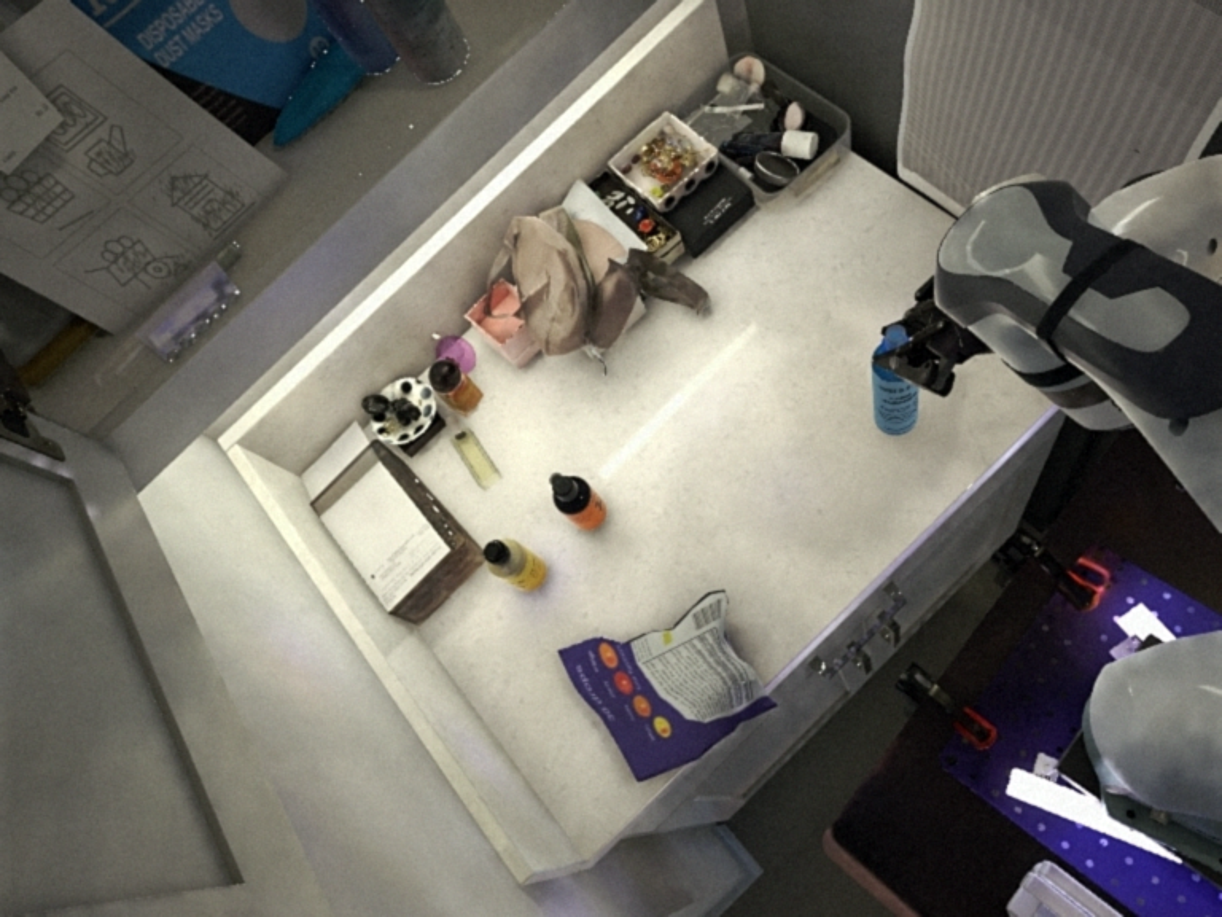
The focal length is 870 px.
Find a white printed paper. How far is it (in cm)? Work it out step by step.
Position in the image: (358, 527)
Edge pixels: (351, 562), (418, 509)
Apparent span = √((418 - 351)² + (562 - 509)²) = 85 px
True span ≈ 10.6 cm
Depth = focal length × true span / apparent span = 870 × 10.6 / 85 = 108.5 cm
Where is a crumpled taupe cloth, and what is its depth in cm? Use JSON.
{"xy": [562, 300], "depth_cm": 99.8}
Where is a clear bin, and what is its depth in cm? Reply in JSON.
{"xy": [810, 180], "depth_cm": 111.5}
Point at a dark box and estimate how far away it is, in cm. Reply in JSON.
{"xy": [360, 464], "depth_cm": 111.1}
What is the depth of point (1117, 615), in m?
0.936
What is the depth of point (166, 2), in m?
0.588
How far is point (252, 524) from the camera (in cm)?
95.9
